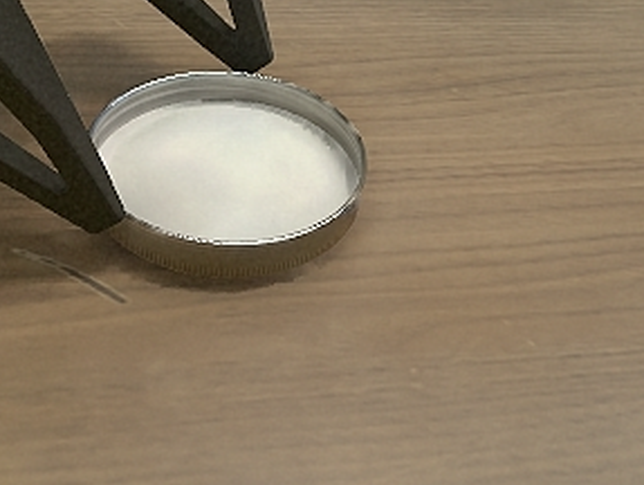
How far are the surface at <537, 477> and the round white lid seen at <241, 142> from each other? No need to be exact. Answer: About 5 in
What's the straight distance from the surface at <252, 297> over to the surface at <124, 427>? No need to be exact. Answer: About 2 in
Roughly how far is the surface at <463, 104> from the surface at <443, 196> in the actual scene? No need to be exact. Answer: About 2 in
